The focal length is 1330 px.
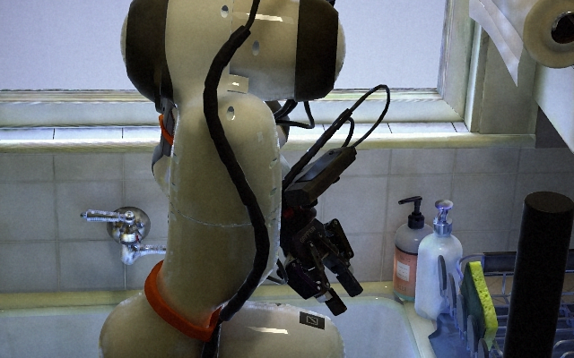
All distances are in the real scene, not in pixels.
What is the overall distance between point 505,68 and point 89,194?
0.702 metres

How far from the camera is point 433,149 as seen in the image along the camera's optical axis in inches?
86.31

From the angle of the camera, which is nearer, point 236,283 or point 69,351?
point 236,283

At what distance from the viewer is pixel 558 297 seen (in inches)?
36.48

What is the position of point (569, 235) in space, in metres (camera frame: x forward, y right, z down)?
(0.908, 0.193, 0.039)

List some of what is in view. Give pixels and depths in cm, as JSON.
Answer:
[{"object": "yellow-green sponge", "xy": [484, 322], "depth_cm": 189.1}, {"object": "faucet lever", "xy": [102, 215], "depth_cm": 207.8}]

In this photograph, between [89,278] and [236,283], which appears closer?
[236,283]

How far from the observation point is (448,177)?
2.220m

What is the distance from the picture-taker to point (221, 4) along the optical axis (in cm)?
126.2

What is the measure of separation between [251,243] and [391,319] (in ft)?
3.432

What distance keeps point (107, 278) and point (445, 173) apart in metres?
0.591

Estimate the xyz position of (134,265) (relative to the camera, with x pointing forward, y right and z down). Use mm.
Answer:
(2224, -253, 144)

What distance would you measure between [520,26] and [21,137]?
2.734 feet

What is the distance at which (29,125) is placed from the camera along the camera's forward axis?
2.162 meters

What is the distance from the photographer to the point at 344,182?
220.0 centimetres

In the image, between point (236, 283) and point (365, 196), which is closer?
point (236, 283)

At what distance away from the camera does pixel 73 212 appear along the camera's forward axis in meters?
2.165

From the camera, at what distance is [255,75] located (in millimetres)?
1262
